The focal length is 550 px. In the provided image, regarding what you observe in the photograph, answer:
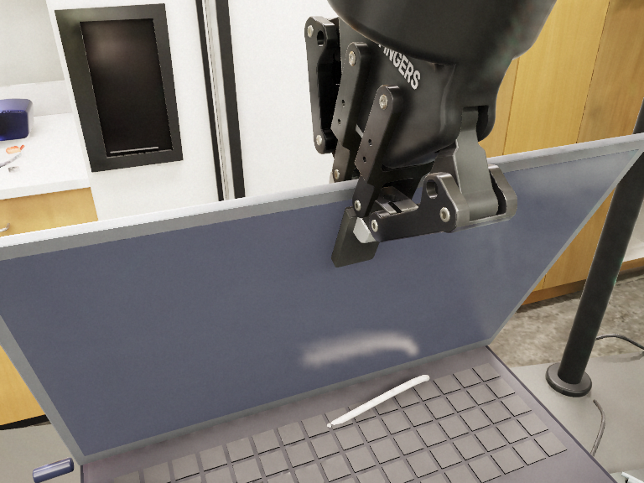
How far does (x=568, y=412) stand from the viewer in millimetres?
613

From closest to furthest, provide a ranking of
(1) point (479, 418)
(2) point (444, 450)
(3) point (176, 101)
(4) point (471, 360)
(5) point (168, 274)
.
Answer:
(5) point (168, 274)
(2) point (444, 450)
(1) point (479, 418)
(4) point (471, 360)
(3) point (176, 101)

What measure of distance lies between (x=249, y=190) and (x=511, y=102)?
92.2 cm

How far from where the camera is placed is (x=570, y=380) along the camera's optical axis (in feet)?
2.08

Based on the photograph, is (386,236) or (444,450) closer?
(386,236)

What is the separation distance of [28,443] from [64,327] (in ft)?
1.41

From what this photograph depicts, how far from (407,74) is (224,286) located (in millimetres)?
136

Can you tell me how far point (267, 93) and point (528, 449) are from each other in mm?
1117

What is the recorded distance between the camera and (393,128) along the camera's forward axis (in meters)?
0.20

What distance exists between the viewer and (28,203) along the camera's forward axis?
1.42 m

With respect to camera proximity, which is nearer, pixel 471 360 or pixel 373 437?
pixel 373 437

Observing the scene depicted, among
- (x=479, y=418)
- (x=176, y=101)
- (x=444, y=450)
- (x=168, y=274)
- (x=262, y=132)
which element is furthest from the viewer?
(x=262, y=132)

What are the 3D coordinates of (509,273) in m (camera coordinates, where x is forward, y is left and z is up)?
(0.374, -0.129, -0.022)

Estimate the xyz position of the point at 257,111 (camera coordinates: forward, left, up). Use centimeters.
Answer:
(135.4, 15.9, 32.2)

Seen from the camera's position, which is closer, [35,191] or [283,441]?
[283,441]

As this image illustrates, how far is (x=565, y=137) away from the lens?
190.2 cm

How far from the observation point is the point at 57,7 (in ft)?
3.65

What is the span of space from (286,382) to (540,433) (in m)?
0.19

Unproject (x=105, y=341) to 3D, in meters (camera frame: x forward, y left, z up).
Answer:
(0.266, 0.106, -0.049)

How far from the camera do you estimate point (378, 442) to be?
391mm

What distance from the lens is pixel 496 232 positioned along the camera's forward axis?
32.1 centimetres

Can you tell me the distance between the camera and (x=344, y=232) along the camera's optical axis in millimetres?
252

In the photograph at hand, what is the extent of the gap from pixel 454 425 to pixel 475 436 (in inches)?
0.64
